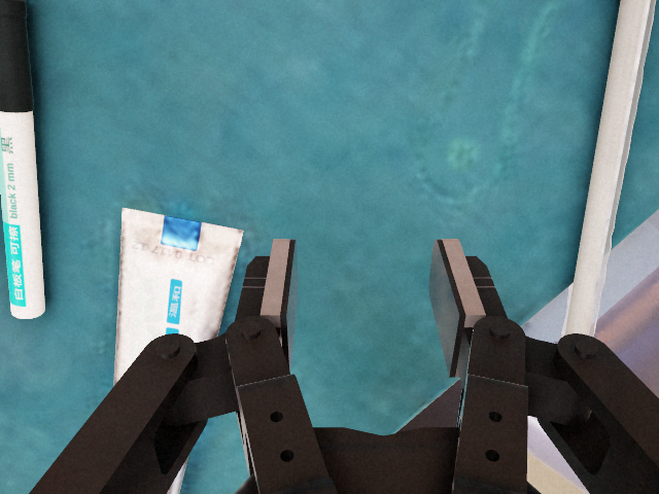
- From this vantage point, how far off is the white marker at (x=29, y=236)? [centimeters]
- roughly 27.0 cm
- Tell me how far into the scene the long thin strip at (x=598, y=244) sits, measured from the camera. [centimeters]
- roughly 26.7 cm
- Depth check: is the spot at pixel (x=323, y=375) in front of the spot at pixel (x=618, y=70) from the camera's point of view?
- no
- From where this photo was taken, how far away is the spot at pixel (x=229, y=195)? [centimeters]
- roughly 27.4 cm
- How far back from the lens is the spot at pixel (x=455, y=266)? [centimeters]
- roughly 16.2 cm
